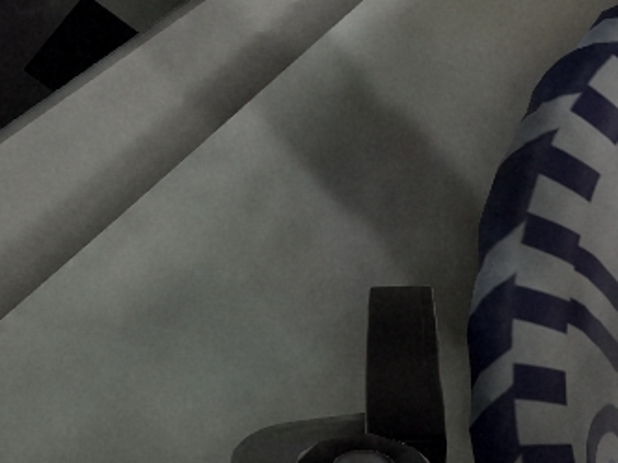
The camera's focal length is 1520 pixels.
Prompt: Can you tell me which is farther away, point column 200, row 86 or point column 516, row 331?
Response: point column 200, row 86

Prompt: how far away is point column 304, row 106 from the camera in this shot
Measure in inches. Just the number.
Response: 7.3

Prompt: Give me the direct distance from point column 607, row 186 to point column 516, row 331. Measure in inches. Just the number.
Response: 0.8

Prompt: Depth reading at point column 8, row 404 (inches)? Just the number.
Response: 6.7

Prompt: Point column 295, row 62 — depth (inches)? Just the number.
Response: 7.3

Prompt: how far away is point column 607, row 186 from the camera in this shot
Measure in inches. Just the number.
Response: 6.5

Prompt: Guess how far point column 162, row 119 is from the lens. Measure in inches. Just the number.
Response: 7.5

